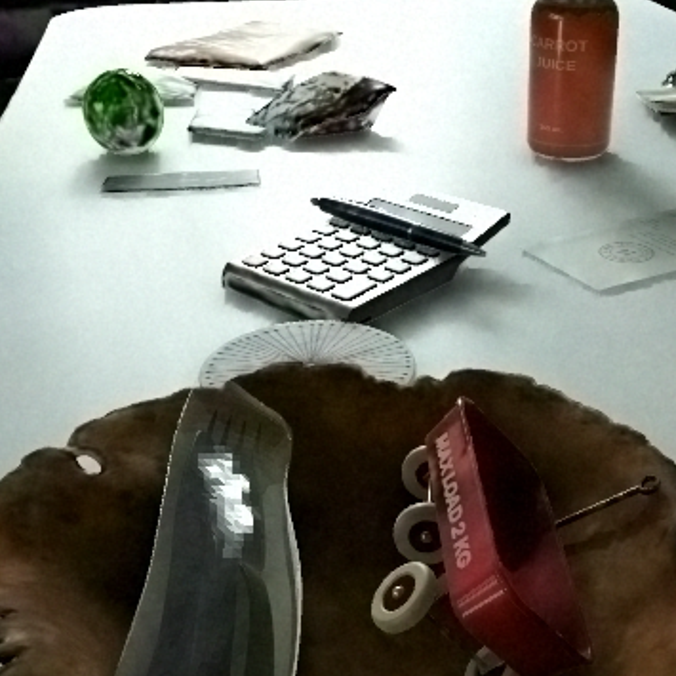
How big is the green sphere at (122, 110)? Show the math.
Physical size ≈ 6.3 cm
Edge pixels: (122, 69), (122, 153)
Size in the image = 153 − 69 = 84 px
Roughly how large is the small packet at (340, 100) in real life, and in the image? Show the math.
Physical size ≈ 11.0 cm
Edge pixels: (257, 112), (390, 94)
Size in the image = √((390 − 257)² + (112 − 94)²) = 134 px
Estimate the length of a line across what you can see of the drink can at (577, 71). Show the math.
Physical size ≈ 6.3 cm
Edge pixels: (529, 70), (614, 73)
Size in the image = √((614 − 529)² + (73 − 70)²) = 85 px
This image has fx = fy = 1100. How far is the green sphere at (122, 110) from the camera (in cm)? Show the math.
Distance from the camera = focal length × physical size / size in the image = 1100 × 6.3 / 84 = 82.5 cm
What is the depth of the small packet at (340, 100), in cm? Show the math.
Distance from the camera = focal length × physical size / size in the image = 1100 × 11.0 / 134 = 90.3 cm
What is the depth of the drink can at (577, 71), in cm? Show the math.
Distance from the camera = focal length × physical size / size in the image = 1100 × 6.3 / 85 = 81.5 cm
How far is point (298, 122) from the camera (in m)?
0.876
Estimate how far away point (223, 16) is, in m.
1.360
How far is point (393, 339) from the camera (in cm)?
55.4
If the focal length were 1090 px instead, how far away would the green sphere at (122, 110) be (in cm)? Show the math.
Distance from the camera = focal length × physical size / size in the image = 1090 × 6.3 / 84 = 81.8 cm
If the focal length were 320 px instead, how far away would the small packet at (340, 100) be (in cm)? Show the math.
Distance from the camera = focal length × physical size / size in the image = 320 × 11.0 / 134 = 26.3 cm
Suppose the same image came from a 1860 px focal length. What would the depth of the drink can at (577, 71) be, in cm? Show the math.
Distance from the camera = focal length × physical size / size in the image = 1860 × 6.3 / 85 = 137.9 cm
